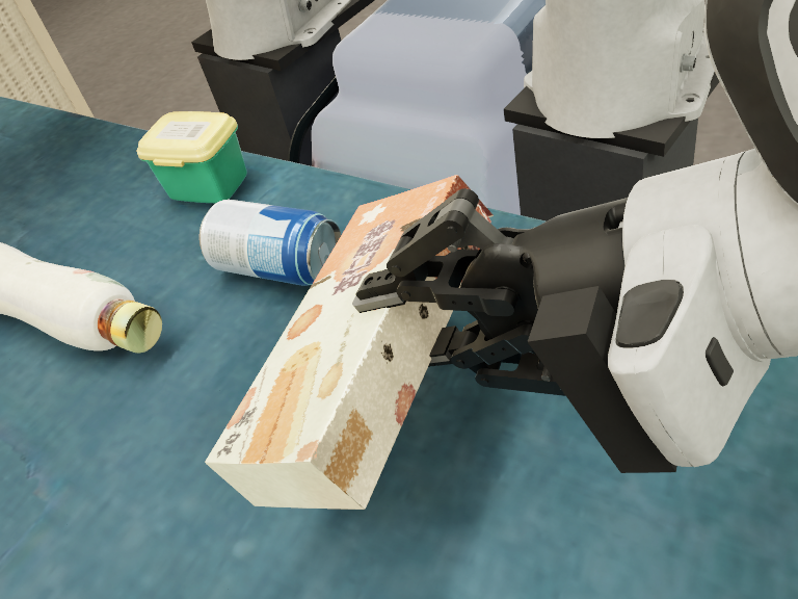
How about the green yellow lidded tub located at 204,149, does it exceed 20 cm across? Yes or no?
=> No
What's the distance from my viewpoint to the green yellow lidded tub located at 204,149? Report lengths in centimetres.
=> 71 cm
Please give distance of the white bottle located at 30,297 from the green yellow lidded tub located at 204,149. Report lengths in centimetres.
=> 21 cm
